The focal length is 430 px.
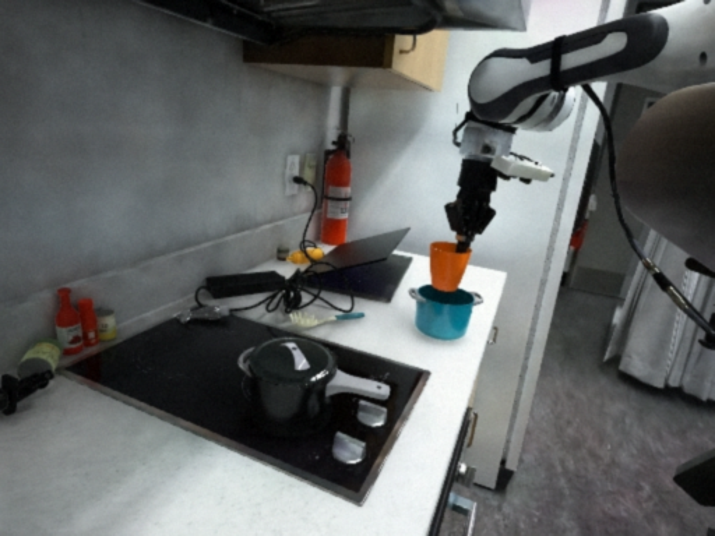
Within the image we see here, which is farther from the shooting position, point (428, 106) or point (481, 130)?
point (428, 106)

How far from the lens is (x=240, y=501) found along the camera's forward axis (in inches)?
17.72

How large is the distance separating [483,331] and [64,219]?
0.785 m

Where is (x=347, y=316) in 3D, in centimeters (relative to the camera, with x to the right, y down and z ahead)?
(-2.1, 9.9, 87.9)

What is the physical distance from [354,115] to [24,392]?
1.191 m

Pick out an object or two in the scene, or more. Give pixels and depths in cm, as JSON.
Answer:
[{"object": "orange cup", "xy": [450, 267], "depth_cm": 77.8}, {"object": "black power adapter", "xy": [254, 285], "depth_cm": 96.2}, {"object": "light grey panel", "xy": [539, 323], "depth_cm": 138.1}, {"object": "black pot", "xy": [282, 402], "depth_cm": 51.6}, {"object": "black laptop", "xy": [374, 257], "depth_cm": 100.0}, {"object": "fire extinguisher", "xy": [331, 193], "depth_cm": 135.7}]

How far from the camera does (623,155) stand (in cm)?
8.6

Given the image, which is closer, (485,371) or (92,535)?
(92,535)

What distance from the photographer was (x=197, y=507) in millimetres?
439

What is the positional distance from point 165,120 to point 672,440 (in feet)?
8.053

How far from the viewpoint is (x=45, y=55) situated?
23.44 inches

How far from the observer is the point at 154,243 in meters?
0.839

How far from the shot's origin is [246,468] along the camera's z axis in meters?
0.493

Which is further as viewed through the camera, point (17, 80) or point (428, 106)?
point (428, 106)

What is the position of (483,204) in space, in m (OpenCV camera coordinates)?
(0.236, -0.118, 0.800)

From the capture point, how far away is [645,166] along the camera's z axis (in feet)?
0.261

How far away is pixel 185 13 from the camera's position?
70.2 cm

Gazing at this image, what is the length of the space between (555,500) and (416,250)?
1.084 metres
